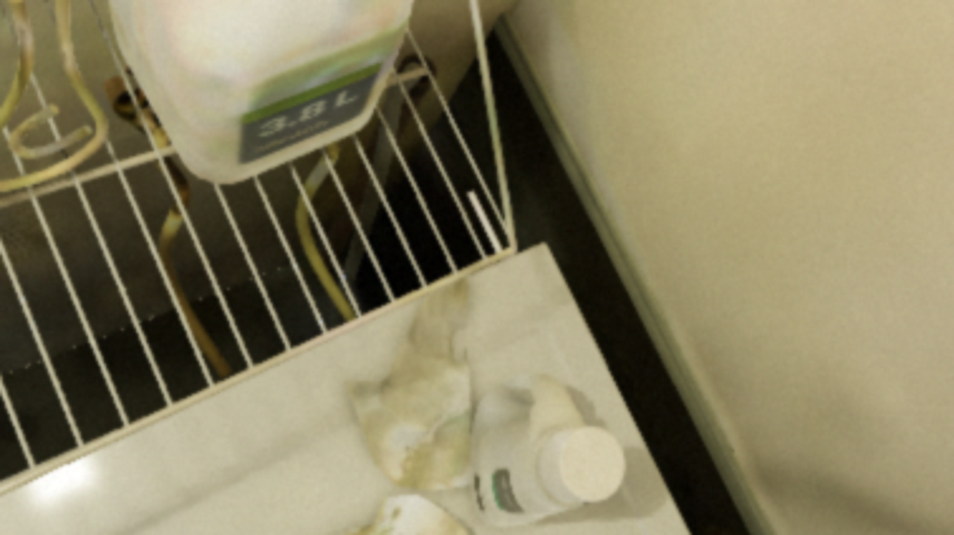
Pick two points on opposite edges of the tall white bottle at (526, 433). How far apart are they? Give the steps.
True size ≈ 13.2 cm
Opposite edges: (524, 374), (529, 522)
Size in the image = sqrt((529 - 524)^2 + (522 - 374)^2) = 148 px
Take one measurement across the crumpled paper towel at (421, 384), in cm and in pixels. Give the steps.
True size ≈ 12.6 cm
Opposite edges: (345, 387), (468, 383)
Size in the image = sqrt((468 - 345)^2 + (387 - 383)^2) = 123 px
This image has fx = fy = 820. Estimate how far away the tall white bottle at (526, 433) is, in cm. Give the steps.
Depth = focal length * true size / size in the image = 820 * 13.2 / 148 = 73.1 cm
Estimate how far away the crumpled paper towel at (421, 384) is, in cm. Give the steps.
Depth = focal length * true size / size in the image = 820 * 12.6 / 123 = 84.0 cm
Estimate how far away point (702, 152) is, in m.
0.848
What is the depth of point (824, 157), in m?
0.715
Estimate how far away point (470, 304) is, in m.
0.888
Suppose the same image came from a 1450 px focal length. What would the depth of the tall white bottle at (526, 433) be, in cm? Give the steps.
Depth = focal length * true size / size in the image = 1450 * 13.2 / 148 = 129.3 cm
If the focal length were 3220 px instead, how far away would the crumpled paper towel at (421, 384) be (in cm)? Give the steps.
Depth = focal length * true size / size in the image = 3220 * 12.6 / 123 = 329.9 cm
